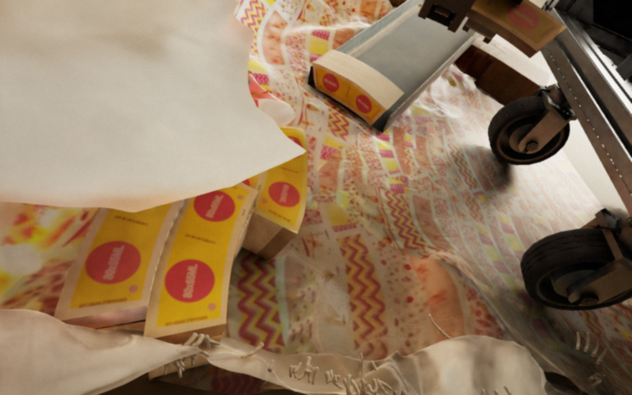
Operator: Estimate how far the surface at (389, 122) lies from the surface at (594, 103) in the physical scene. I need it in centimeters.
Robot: Approx. 32.4 cm
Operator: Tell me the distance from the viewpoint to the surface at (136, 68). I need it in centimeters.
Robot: Approx. 34.2 cm
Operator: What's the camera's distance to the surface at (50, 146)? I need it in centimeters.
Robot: Approx. 24.9 cm
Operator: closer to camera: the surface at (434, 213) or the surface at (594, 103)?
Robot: The surface at (594, 103)
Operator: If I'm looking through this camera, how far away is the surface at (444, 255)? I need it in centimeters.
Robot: Approx. 51.7 cm
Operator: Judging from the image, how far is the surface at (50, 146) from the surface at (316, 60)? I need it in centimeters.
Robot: Approx. 55.9 cm
